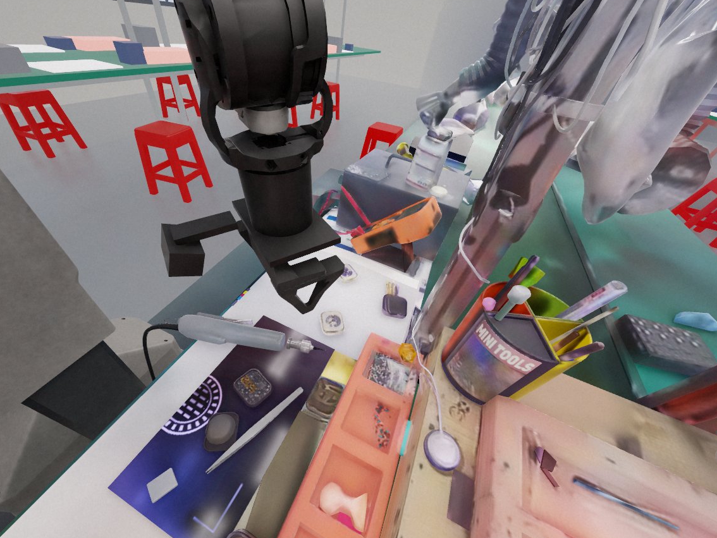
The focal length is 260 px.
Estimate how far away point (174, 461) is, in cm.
28.9
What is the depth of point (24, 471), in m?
0.567
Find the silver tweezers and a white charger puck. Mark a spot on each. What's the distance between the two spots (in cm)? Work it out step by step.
Silver tweezers: pixel (242, 442), depth ≈ 30.1 cm
White charger puck: pixel (443, 448), depth ≈ 26.0 cm
Gap in the image plane ≈ 21.3 cm
Depth gap = 30.1 − 26.0 = 4.1 cm
Straight-line distance = √(gap in the image plane² + depth gap²) = √(21.3² + 4.1²) = 21.7 cm
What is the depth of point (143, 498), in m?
0.265
